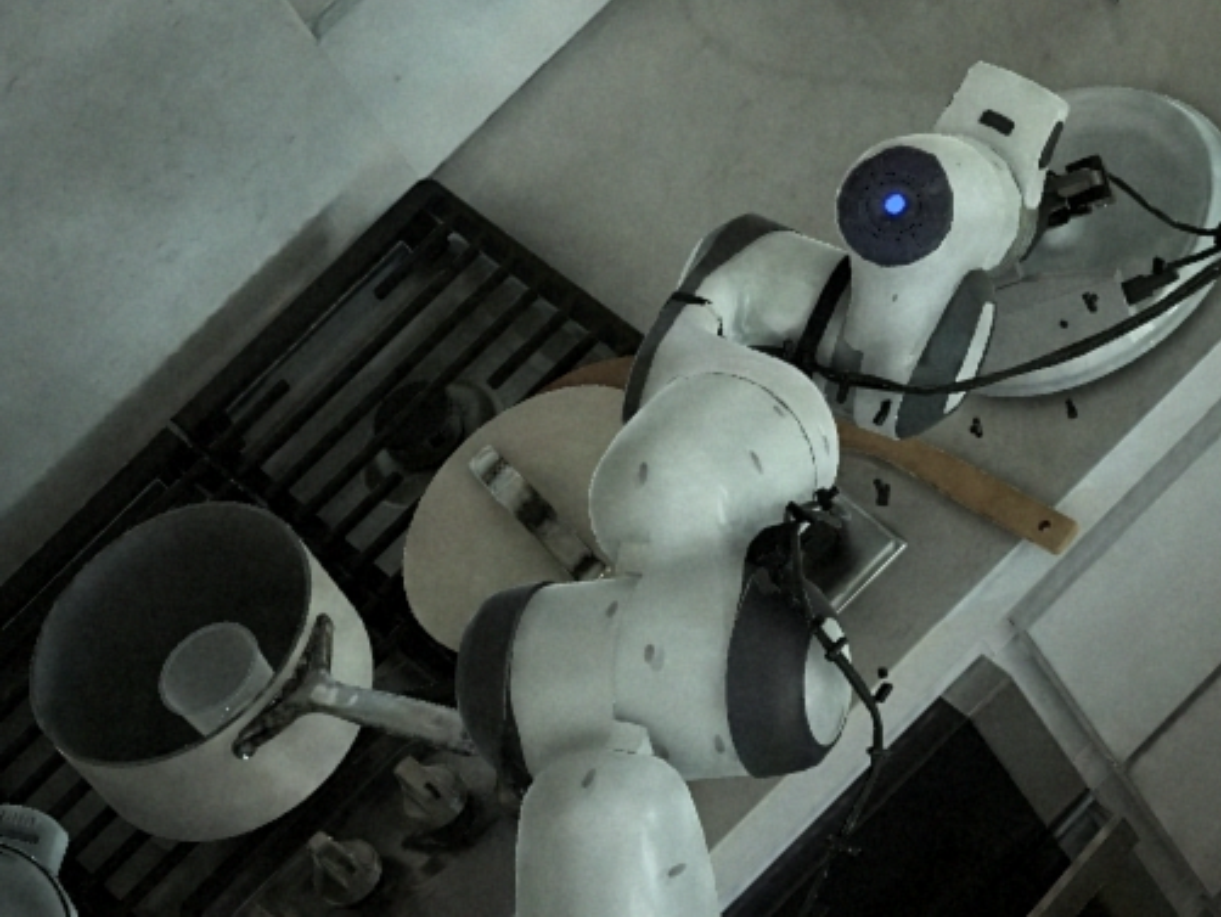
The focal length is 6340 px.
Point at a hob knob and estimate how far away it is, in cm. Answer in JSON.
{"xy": [358, 872], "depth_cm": 392.3}
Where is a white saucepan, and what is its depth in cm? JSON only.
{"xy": [134, 575], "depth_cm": 403.0}
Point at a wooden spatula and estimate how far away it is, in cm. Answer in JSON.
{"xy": [952, 477], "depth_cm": 395.1}
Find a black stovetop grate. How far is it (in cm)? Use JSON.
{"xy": [181, 482], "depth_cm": 418.2}
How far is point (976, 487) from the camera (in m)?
3.94
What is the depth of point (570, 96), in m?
4.33
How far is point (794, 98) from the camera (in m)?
4.23
